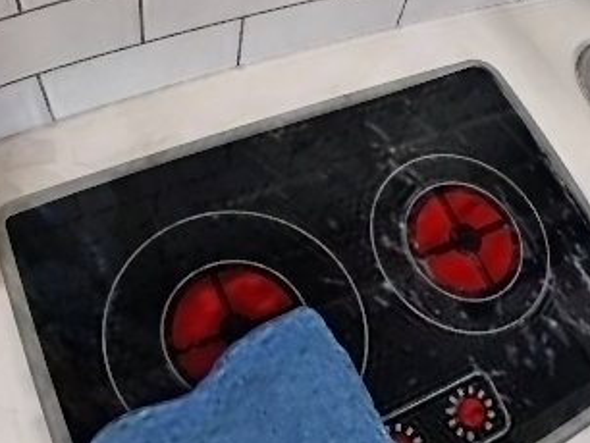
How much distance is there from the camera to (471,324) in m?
0.26

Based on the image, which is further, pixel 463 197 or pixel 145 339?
pixel 463 197

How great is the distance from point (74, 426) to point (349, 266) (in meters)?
0.13

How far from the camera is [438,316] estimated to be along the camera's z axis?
0.863 feet

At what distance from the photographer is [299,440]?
0.22 meters

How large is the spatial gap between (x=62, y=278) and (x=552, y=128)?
0.874 ft

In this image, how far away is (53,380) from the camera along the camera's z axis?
8.84 inches

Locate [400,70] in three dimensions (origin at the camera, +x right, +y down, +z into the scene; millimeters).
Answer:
(58, -81, 331)

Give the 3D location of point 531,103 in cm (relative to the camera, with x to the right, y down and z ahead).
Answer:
(13.5, -6.7, 33.7)

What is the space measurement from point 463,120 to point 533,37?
100 mm

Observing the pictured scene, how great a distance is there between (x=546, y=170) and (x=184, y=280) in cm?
19.3

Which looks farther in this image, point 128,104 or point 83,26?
point 128,104

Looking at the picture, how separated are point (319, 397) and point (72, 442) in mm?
95

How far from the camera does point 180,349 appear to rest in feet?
0.79

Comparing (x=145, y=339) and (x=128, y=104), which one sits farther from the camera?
(x=128, y=104)

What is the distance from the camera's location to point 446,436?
0.24 metres

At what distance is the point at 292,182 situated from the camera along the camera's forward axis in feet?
0.93

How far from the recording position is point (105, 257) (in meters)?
0.25

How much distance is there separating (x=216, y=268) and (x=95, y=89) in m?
0.10

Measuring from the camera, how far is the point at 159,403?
0.741 feet

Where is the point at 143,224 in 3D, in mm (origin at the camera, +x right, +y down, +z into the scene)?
(-64, 1, 261)
